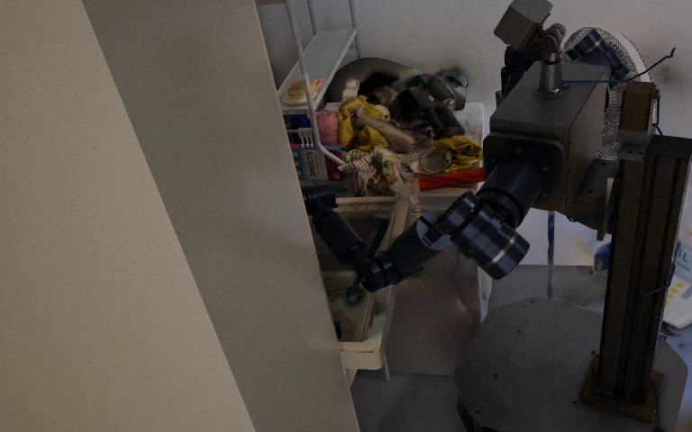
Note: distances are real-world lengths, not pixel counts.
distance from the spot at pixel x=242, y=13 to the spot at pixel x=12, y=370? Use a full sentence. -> The spot at pixel x=242, y=13 and the spot at pixel x=12, y=370 sit about 0.64 meters from each other.
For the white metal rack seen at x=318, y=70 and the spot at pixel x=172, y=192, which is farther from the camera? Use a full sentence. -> As for the white metal rack seen at x=318, y=70 and the spot at pixel x=172, y=192, the farther away is the white metal rack seen at x=318, y=70.
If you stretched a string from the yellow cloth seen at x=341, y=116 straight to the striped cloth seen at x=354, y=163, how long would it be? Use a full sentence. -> The distance of the yellow cloth seen at x=341, y=116 from the striped cloth seen at x=354, y=163 is about 0.19 meters.
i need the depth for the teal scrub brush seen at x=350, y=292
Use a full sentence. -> Along the camera's viewing axis, the teal scrub brush seen at x=350, y=292 is 1.84 meters out.
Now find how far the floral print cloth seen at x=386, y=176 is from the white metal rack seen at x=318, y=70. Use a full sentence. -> The straight-line distance between the white metal rack seen at x=318, y=70 and the floral print cloth seen at x=386, y=176 is 0.44 meters.
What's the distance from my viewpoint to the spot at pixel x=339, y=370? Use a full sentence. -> The estimated depth of the spot at pixel x=339, y=370 from the camera is 1.35 meters.
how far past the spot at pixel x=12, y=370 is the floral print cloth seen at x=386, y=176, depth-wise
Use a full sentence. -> Along the optical axis, the floral print cloth seen at x=386, y=176 is offset behind the spot at pixel x=12, y=370 by 0.89 meters.
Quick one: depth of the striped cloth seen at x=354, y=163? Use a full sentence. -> The striped cloth seen at x=354, y=163 lies at roughly 1.81 meters from the camera.
